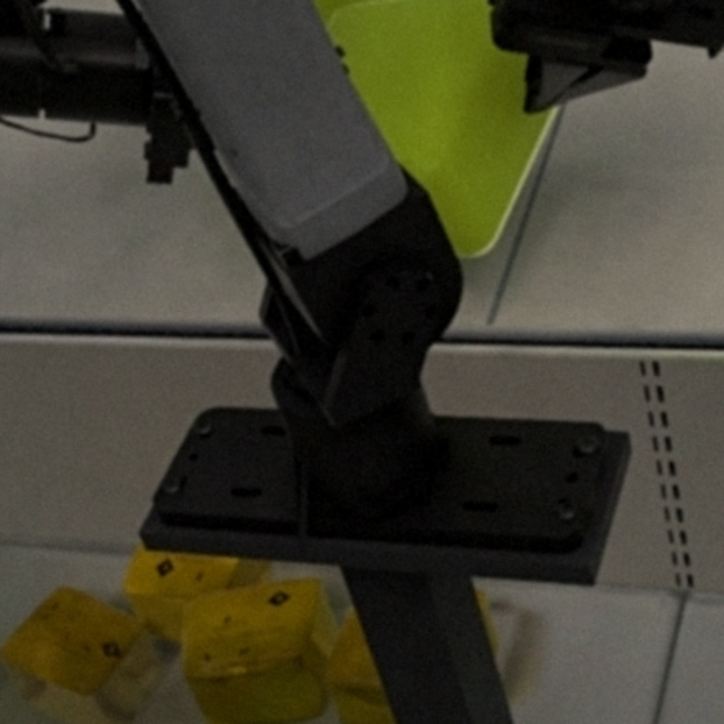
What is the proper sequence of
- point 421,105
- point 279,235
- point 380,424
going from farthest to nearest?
point 421,105, point 380,424, point 279,235

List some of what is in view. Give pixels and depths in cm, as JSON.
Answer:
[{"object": "yellow tissue pack", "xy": [245, 678], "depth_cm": 126.4}]

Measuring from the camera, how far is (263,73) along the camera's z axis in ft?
1.903

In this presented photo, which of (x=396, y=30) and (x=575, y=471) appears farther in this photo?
(x=396, y=30)

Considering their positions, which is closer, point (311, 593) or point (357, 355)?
point (357, 355)

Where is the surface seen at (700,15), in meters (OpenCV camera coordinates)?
(0.142, -0.146, 0.696)

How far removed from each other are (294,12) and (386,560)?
0.246m

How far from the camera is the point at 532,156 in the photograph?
79.5 cm

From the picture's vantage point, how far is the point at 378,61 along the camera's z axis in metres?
0.799

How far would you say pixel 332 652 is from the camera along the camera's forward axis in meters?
1.261

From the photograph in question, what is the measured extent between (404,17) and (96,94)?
0.160 meters

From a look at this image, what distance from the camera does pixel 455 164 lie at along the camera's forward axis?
0.744m

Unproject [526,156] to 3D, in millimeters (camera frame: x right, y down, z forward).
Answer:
(78, -98, 785)

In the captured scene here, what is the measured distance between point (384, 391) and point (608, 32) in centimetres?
17.8

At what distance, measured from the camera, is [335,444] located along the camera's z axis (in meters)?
0.677

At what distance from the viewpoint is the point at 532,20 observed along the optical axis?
2.220 ft

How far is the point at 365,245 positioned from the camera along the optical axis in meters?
0.623

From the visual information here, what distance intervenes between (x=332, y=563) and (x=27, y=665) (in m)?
0.680
